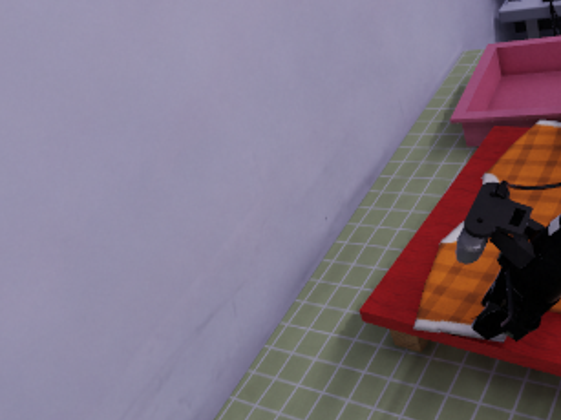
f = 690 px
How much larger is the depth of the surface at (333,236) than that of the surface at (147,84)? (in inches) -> 14.3 in
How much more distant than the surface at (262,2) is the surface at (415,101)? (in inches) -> 16.9 in
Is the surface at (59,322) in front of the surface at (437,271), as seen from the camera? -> yes
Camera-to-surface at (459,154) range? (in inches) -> 47.9 in
